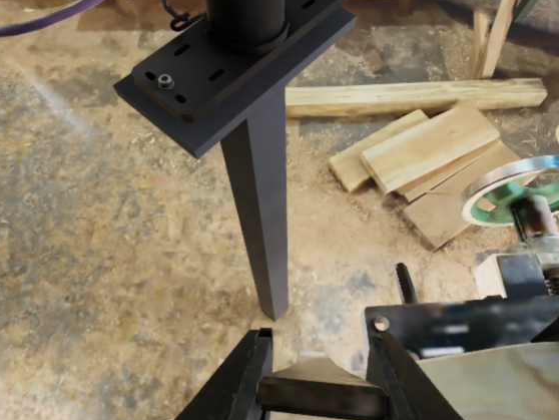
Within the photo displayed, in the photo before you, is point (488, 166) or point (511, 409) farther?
point (488, 166)

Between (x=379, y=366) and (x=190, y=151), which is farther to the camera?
(x=190, y=151)

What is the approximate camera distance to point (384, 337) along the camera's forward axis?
0.294 ft

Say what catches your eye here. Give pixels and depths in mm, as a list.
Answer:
- round handwheel (488, 186): 567 mm
- long pale wood plank (502, 94): 1469 mm

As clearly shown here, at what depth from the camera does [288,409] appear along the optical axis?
0.219ft

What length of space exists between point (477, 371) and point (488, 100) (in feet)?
4.86

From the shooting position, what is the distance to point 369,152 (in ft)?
4.50

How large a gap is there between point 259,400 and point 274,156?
1.536 ft

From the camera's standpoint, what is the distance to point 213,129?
0.35m

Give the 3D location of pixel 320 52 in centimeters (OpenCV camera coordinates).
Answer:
(3.8, -14.7, 40.0)

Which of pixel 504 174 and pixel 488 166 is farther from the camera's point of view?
pixel 488 166

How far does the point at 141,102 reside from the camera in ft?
1.20

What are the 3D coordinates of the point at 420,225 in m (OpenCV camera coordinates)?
(0.432, 0.046, 1.309)

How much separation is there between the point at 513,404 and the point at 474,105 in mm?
1411

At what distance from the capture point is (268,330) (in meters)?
0.09

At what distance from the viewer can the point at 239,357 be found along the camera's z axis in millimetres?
80

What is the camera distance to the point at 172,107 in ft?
1.06

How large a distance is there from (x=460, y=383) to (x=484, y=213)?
1.627ft
